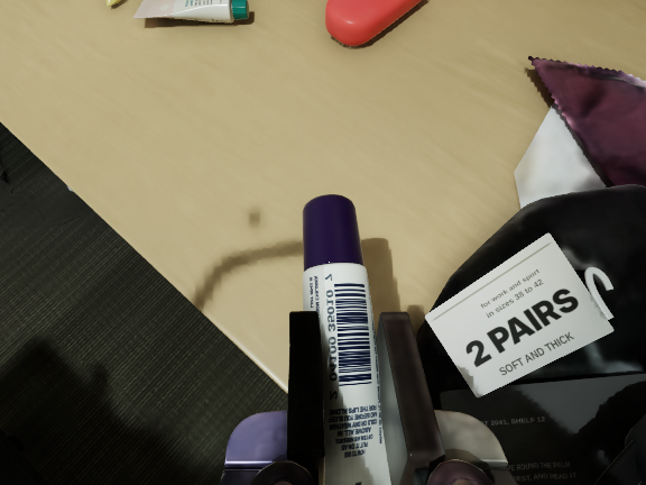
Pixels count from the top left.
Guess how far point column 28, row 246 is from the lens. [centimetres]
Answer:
Roughly 99.7 cm.
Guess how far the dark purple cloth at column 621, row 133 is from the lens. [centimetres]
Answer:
Roughly 20.6 cm.
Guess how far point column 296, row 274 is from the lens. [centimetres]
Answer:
Roughly 19.8 cm.
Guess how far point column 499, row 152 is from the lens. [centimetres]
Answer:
Roughly 22.5 cm.
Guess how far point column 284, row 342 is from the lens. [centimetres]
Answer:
Roughly 18.7 cm.
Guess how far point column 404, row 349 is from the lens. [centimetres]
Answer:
Roughly 9.3 cm.
